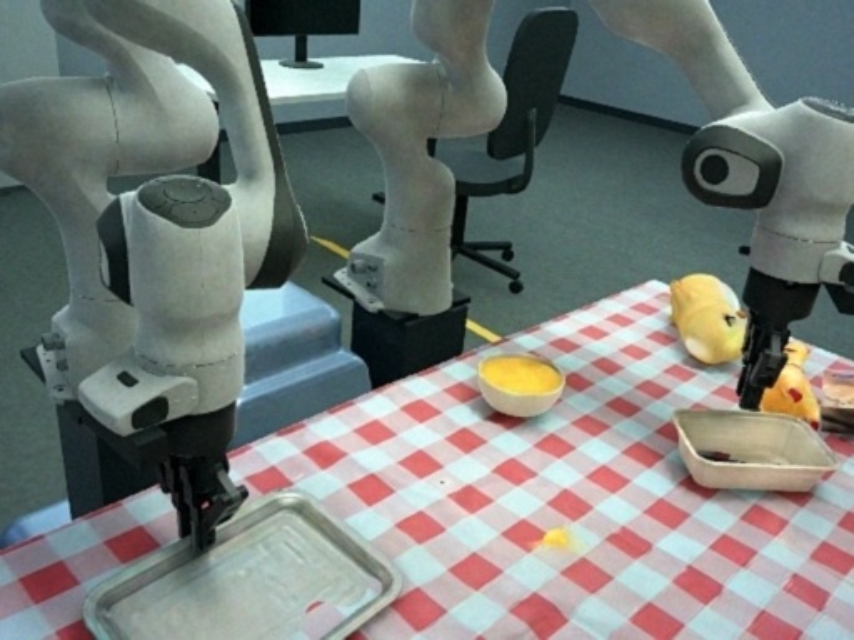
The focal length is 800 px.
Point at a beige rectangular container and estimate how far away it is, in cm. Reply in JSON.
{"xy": [758, 449], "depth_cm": 103.0}
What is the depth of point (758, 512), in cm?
92.5
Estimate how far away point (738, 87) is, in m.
0.93
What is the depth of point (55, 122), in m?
0.83
